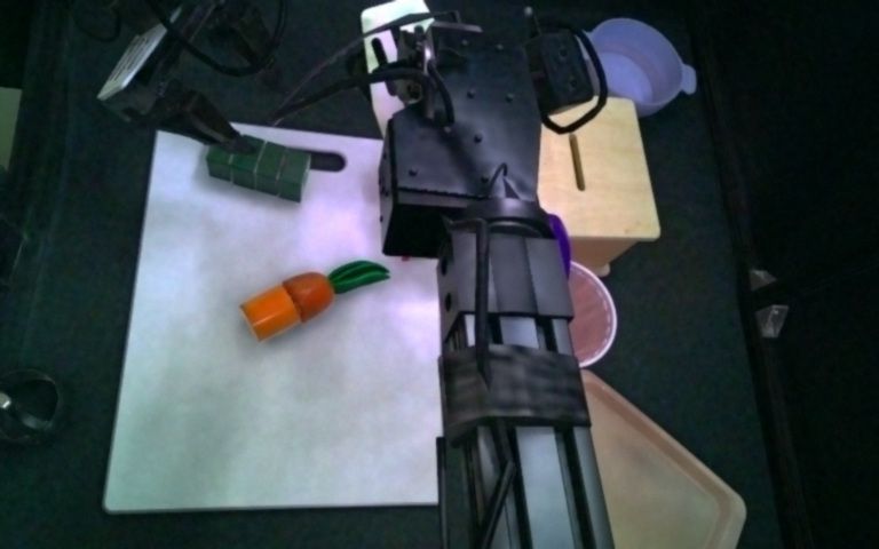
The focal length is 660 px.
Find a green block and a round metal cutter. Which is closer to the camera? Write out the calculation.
Green block: at (274, 169), depth ≈ 60.4 cm
Round metal cutter: at (54, 423), depth ≈ 51.2 cm
Comparison: 51.2 < 60.4
Closer to the camera: round metal cutter
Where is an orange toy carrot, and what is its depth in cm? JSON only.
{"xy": [318, 286], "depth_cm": 57.4}
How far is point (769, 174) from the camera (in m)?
0.733
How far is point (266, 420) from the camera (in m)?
0.565
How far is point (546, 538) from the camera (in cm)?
19.2
